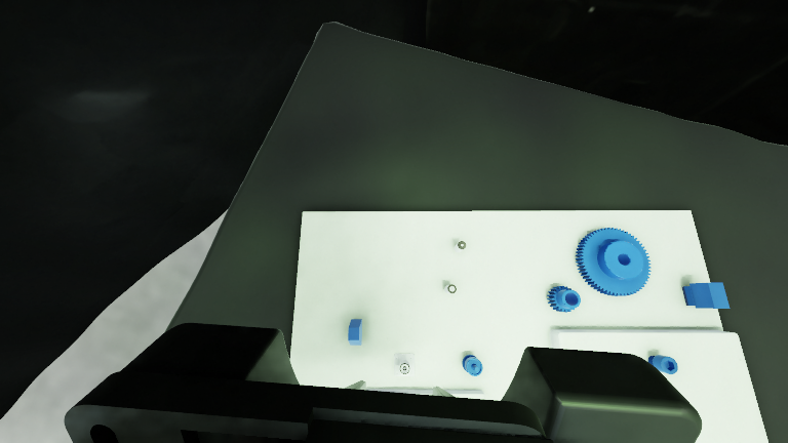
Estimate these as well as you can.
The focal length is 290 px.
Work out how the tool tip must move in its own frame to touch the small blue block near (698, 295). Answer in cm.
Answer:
right by 25.2, down by 1.8 and forward by 12.4
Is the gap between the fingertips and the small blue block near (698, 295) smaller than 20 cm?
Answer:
No.
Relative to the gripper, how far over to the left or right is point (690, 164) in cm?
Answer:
right by 29.2
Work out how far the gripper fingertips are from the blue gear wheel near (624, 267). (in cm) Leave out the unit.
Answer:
23.1
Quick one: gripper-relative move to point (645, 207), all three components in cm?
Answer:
right by 24.1, up by 4.0 and forward by 19.2
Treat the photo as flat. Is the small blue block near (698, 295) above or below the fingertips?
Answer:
Above.
